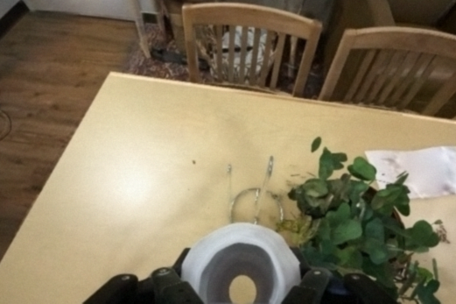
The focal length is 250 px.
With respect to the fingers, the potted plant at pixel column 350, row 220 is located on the right.
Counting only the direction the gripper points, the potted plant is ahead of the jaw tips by 21.6cm.
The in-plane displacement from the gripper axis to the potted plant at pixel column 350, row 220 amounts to 17.4cm right and 3.0cm down.
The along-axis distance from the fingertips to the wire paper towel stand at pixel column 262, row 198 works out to 27.2cm.
